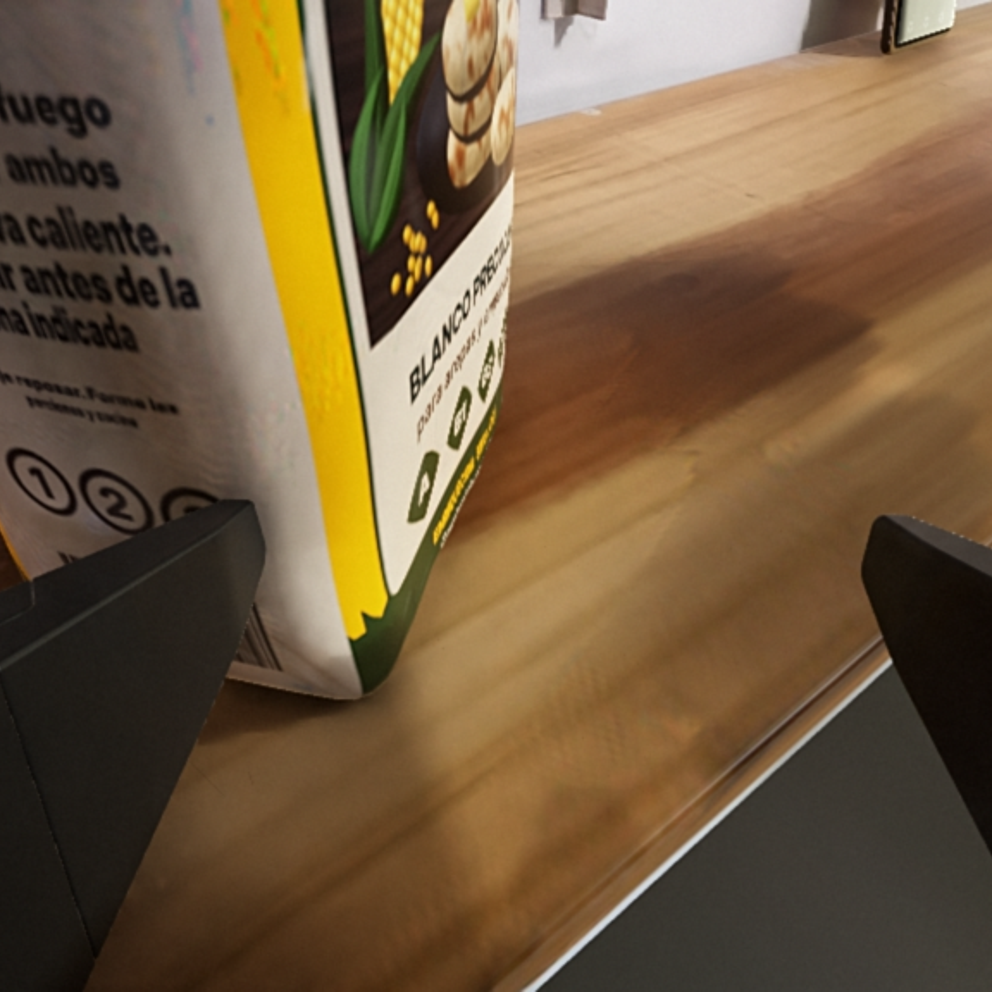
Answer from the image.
1. How far forward must the end effector still travel before its fingertips come level with point <496, 720>? A rough figure will do.
About 0.01 m, forward only.
2. Give the end-effector-frame move to point <264, 693>, all three parts. A rough figure will do.
0.05 m to the left, 0.04 m down and 0.02 m forward in the hand's frame.
3. In the image from the wrist camera, what shift lines the gripper up on point <496, 720>? A rough figure will do.
0.01 m to the left and 0.04 m down, roughly.
